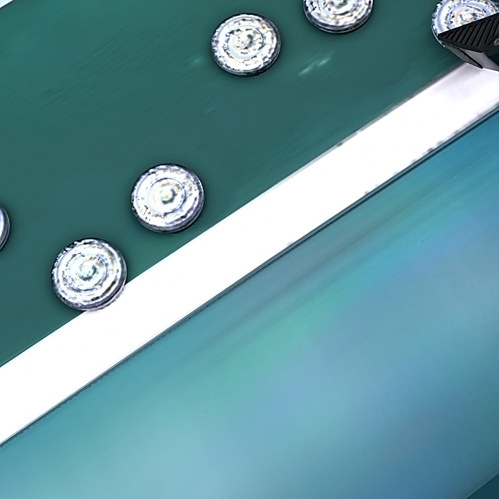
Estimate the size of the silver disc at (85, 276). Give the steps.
Actual size ≈ 4.7 cm
Edge pixels: (61, 301), (115, 247)
Size in the image = √((115 - 61)² + (301 - 247)²) = 76 px
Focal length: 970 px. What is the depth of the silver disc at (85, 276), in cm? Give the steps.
Distance = focal length × actual size / size in the image = 970 × 4.7 / 76 = 60.0 cm
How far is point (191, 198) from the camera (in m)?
0.616
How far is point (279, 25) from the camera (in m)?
0.667
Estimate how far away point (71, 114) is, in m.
0.654
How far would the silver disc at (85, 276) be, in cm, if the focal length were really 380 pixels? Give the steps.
Distance = focal length × actual size / size in the image = 380 × 4.7 / 76 = 23.5 cm
